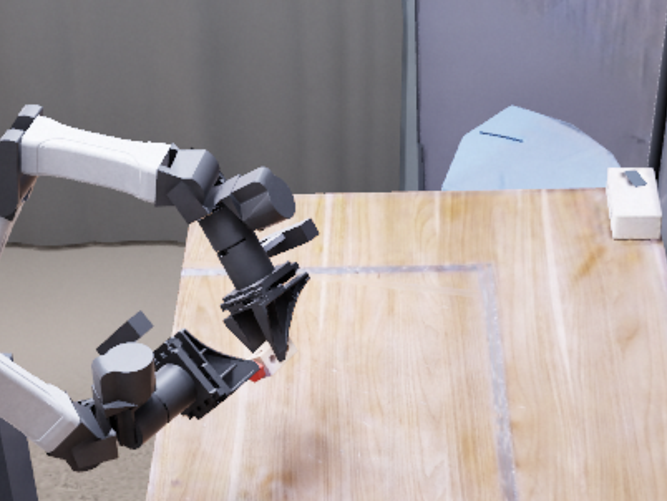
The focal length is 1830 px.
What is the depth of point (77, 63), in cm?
416.4
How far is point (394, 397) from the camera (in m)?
2.531
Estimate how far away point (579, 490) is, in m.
2.354
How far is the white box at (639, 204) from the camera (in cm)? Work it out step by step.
Actual size ≈ 8.1 cm
Endpoints: (607, 204), (659, 204)
Size in the image = 659 − 607 = 52 px
Distance = focal length × actual size / size in the image = 1830 × 8.1 / 52 = 285.1 cm
